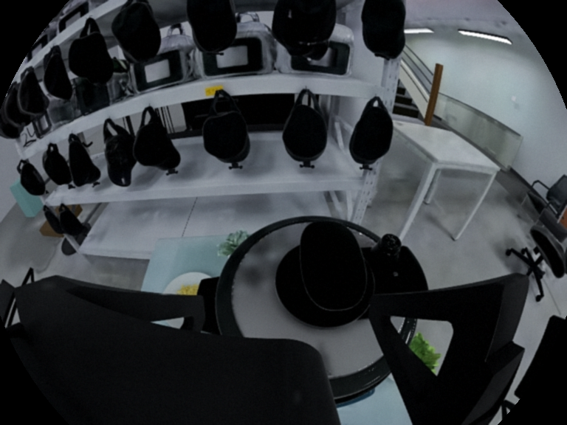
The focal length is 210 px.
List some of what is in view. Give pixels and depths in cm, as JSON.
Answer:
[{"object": "black hanging accessory", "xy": [379, 34], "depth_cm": 38.6}]

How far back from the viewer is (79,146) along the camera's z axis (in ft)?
1.723

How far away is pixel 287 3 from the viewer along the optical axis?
34.0 cm

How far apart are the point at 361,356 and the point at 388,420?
29.8 cm

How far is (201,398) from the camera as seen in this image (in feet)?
0.043

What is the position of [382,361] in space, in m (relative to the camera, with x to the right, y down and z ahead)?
(0.093, 0.139, 0.143)

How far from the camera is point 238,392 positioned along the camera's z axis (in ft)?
0.047

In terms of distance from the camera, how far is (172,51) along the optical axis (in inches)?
22.05

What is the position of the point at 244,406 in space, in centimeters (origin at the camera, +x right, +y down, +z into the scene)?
(-0.3, 1.7, 1.2)

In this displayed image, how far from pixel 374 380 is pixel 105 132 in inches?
38.38

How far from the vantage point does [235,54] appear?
610 millimetres

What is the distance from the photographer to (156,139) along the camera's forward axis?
1.808 ft

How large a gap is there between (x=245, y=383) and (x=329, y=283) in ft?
0.503

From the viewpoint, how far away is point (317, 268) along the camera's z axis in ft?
0.552

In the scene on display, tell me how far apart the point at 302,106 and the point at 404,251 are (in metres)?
0.470

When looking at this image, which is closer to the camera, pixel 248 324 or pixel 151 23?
pixel 248 324

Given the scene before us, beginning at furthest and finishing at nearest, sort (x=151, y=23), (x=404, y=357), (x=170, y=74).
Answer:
1. (x=170, y=74)
2. (x=151, y=23)
3. (x=404, y=357)

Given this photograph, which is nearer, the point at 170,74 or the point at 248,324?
the point at 248,324
